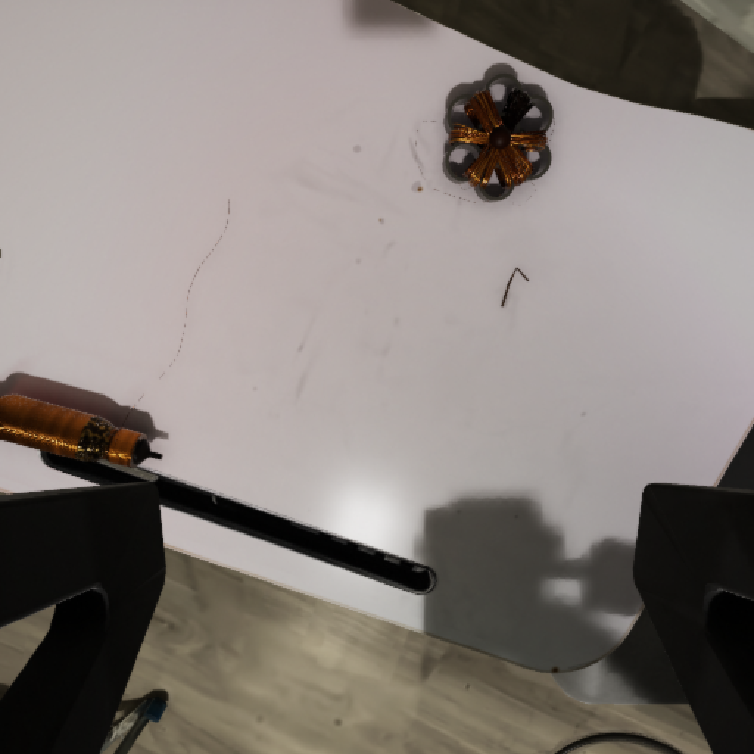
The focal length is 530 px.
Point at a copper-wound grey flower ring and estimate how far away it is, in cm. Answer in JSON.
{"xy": [489, 137], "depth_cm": 29.2}
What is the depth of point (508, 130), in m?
0.291
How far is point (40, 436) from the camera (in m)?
0.317
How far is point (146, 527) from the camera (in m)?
0.065
